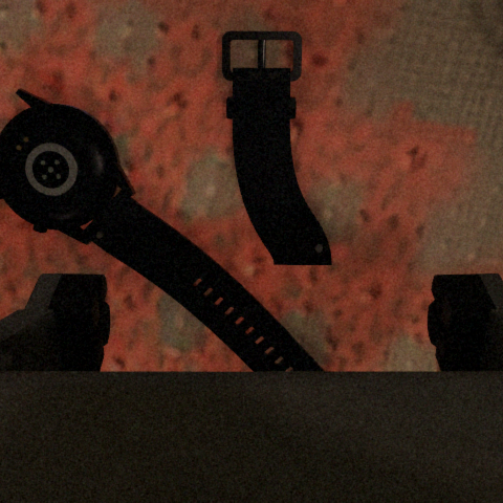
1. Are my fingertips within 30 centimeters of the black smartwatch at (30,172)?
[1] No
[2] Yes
2
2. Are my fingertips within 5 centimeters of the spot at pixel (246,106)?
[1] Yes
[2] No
2
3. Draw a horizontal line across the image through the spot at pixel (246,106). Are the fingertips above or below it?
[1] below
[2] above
1
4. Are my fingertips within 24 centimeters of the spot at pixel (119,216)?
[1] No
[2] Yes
2
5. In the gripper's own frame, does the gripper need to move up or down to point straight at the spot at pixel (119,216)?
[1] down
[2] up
1
